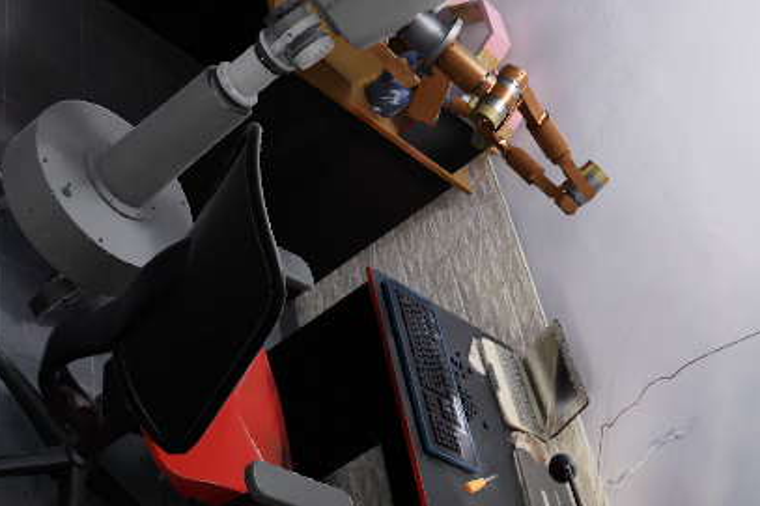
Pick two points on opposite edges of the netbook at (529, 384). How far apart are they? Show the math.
True span ≈ 23.2 cm
Opposite edges: (492, 397), (578, 368)
Span in the image = √((578 - 492)² + (397 - 368)²) = 91 px
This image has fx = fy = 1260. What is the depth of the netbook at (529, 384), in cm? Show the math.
Distance from the camera = focal length × true span / span in the image = 1260 × 23.2 / 91 = 321.2 cm
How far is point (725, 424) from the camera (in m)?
3.002
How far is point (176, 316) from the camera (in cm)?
250.8
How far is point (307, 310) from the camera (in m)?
4.183
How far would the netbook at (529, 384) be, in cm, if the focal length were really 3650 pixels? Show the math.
Distance from the camera = focal length × true span / span in the image = 3650 × 23.2 / 91 = 930.5 cm
